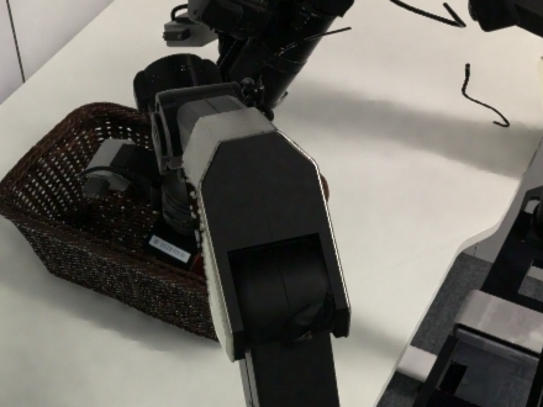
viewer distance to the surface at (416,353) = 1.81 metres.
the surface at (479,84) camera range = 1.27 metres.
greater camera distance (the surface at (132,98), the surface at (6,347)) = The surface at (132,98).
